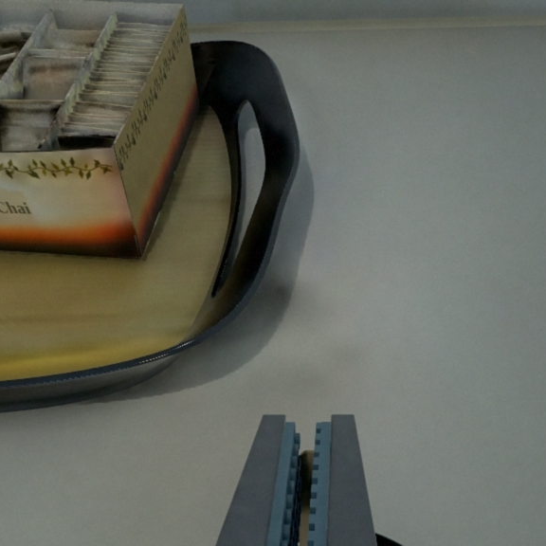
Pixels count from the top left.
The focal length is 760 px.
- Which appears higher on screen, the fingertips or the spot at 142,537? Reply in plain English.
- The fingertips are higher in the image.
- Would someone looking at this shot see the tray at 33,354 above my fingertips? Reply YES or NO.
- YES.
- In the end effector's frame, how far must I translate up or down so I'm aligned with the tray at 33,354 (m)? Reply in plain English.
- In the gripper frame, the vertical correction needed to align with the tray at 33,354 is 0.06 metres down.
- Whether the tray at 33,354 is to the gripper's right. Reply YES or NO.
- NO
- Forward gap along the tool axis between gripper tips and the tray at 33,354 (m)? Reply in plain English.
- The axial distance from the jaws to the tray at 33,354 is 0.19 metres.
